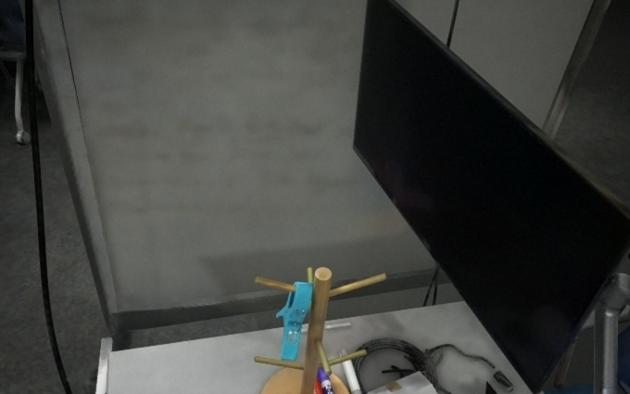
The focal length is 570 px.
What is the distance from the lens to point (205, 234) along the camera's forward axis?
1661 millimetres

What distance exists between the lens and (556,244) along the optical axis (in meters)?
0.733

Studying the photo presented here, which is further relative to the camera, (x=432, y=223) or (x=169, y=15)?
(x=169, y=15)

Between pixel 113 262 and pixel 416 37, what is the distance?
1.125 meters

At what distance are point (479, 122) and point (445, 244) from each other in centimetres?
25.8

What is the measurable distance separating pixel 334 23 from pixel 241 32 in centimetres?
21.6

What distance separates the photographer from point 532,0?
140.5 cm

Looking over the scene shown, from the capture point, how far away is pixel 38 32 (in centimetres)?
115.3

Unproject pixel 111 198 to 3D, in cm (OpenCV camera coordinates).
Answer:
(-52.9, 0.5, 150.3)

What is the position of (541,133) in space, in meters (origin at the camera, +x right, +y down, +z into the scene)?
(0.286, -0.081, 0.722)

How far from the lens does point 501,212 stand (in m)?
0.827

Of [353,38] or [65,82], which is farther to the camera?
[353,38]

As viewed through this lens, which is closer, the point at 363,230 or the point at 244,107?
the point at 244,107

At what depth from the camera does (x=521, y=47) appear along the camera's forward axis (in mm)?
1490

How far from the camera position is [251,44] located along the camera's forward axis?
4.300 ft

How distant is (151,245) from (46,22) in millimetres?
688

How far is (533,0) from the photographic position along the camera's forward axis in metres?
1.406
